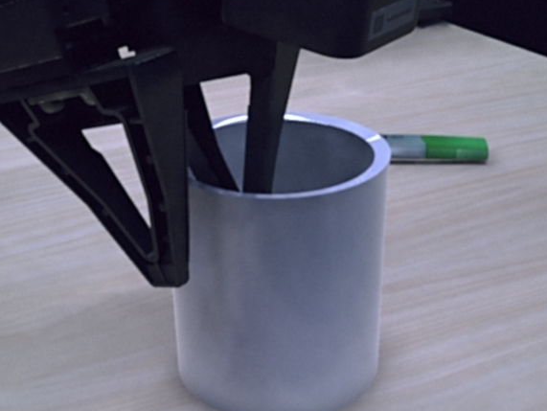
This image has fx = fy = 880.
So which is further, pixel (x=456, y=40) or pixel (x=168, y=269)?
pixel (x=456, y=40)

pixel (x=454, y=251) vs pixel (x=230, y=98), which is further away
pixel (x=230, y=98)

What depth would a depth sensor at the camera report for pixel (x=122, y=61)?
245 millimetres

